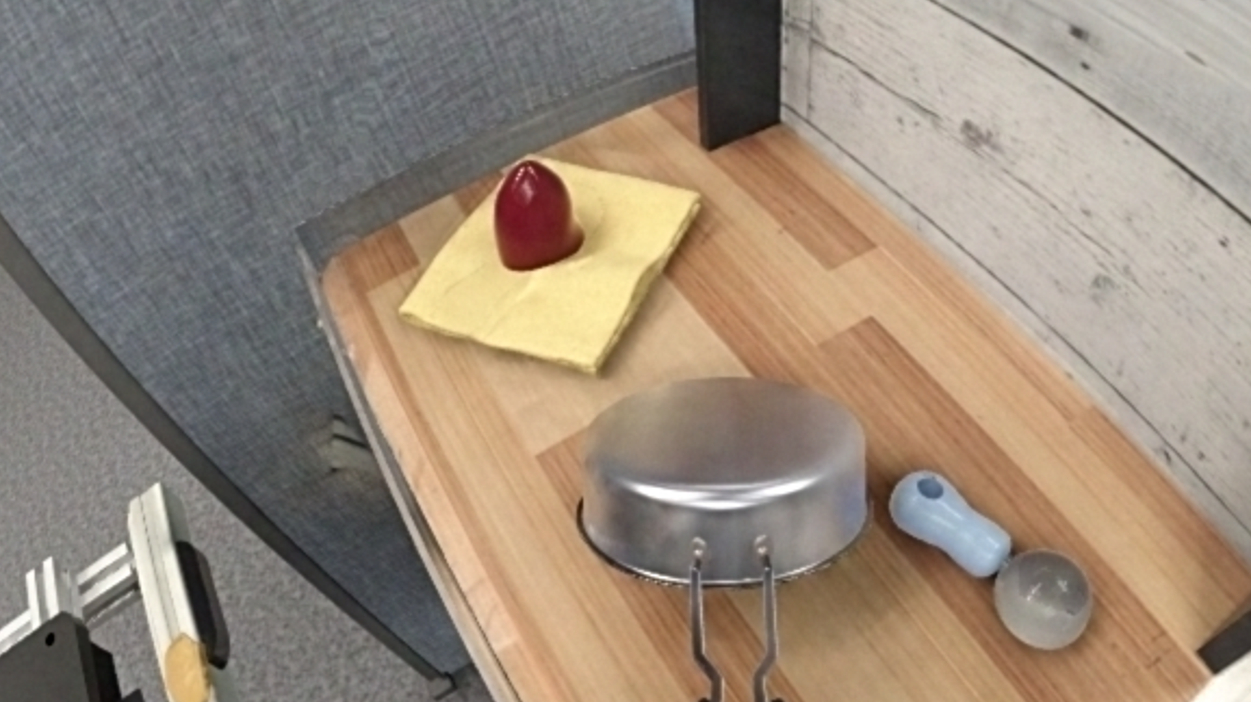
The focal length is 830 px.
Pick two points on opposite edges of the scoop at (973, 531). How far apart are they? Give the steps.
Physical size ≈ 8.0 cm
Endpoints: (912, 474), (1080, 632)
Size in the image = √((1080 - 912)² + (632 - 474)²) = 231 px
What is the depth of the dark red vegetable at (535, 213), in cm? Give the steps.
Physical size ≈ 3.6 cm
Endpoints: (494, 229), (572, 199)
Size in the image = √((572 - 494)² + (229 - 199)²) = 84 px
Distance = focal length × physical size / size in the image = 830 × 3.6 / 84 = 35.6 cm
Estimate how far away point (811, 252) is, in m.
0.369
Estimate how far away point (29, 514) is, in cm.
99.4
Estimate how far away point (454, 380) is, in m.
0.337
